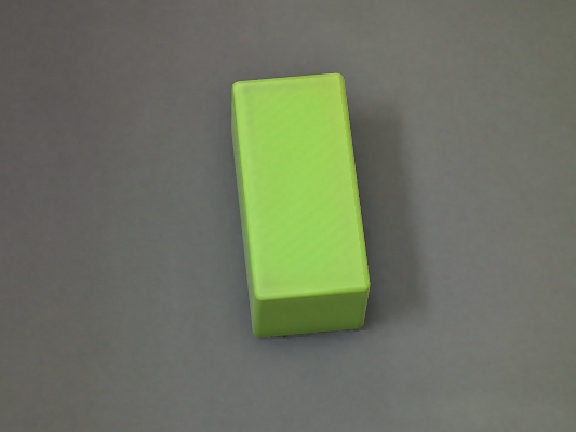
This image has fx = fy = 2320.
The point at [397, 79] — depth (inches)? Round it.
Answer: 26 in
How far away does the green block @ [294, 237] sit from the point where this was shot (inches)? Round it.
Answer: 24 in
How far away from the viewer does the point at [459, 426] sit (inches)? Round it.
Answer: 24 in
Camera-to-point at [157, 350] range (inches)? Round it.
Answer: 24 in
Guess how far the point at [201, 431] is from the lens. Report lengths in inches. Round it.
Answer: 24 in
For this image, determine the depth of the point at [444, 347]. Report lengths in inches. Round it.
Answer: 25 in
